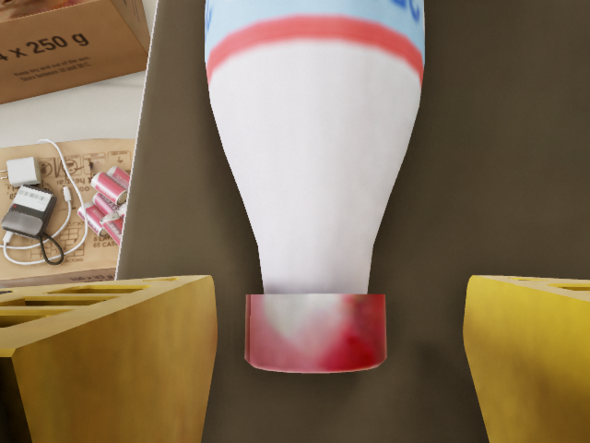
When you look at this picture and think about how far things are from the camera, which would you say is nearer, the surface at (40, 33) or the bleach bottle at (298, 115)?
It looks like the bleach bottle at (298, 115) is nearer.
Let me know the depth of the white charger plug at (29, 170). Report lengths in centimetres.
Maybe 87.3cm.
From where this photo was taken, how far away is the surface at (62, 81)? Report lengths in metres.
Roughly 1.123m from the viewpoint.
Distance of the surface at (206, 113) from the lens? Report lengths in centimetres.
11.9cm from the camera.
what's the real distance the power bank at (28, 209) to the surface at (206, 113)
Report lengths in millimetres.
It's about 858mm.
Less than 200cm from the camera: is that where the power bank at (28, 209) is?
Yes
